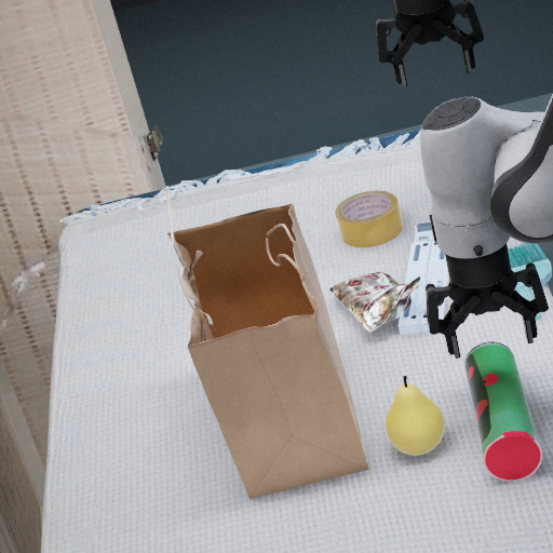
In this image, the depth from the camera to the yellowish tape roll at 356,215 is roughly 2.6 m.
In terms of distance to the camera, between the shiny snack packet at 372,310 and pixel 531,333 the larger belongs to the shiny snack packet at 372,310.
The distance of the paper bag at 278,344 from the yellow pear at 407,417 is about 0.2 m.
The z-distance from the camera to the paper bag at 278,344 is 1.9 m.
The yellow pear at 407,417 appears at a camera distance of 2.0 m.
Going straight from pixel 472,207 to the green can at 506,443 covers 0.3 m.
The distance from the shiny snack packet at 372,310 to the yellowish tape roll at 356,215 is 0.3 m.
